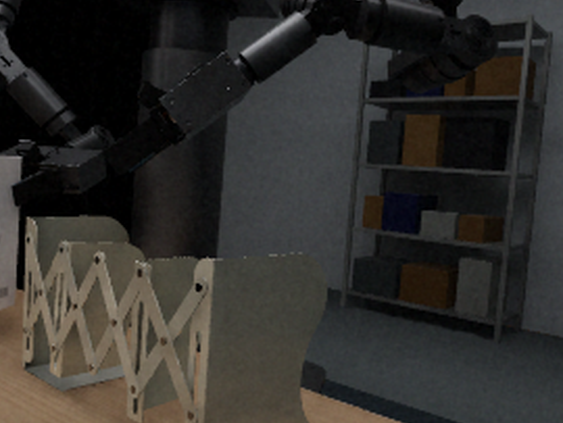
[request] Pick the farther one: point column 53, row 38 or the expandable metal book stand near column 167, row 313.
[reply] Point column 53, row 38.
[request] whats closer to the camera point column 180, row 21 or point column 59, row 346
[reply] Point column 59, row 346.
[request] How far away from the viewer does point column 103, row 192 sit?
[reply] 2.325 m.
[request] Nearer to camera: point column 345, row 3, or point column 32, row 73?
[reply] Point column 345, row 3.
